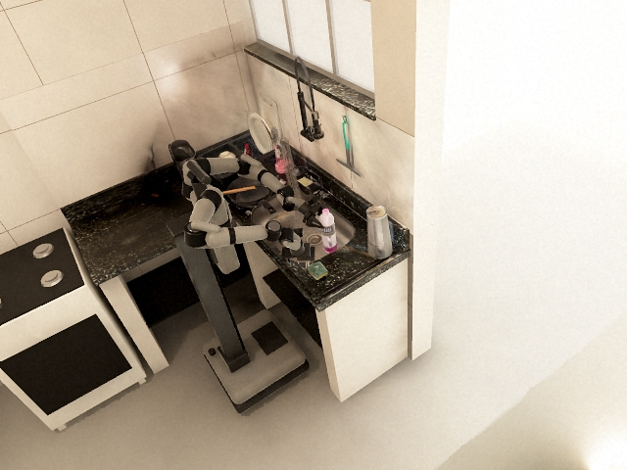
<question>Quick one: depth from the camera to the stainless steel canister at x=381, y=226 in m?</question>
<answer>The distance between the lens and the stainless steel canister at x=381, y=226 is 2.12 m.</answer>
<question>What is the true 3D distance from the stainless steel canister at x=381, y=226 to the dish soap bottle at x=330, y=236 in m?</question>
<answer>The segment joining the stainless steel canister at x=381, y=226 and the dish soap bottle at x=330, y=236 has a length of 0.24 m.</answer>
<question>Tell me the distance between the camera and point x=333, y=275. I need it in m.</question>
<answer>Along the camera's viewing axis, point x=333, y=275 is 2.19 m out.</answer>
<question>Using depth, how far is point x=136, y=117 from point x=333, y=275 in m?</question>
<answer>The distance separating point x=136, y=117 and point x=333, y=275 is roughly 1.47 m.</answer>
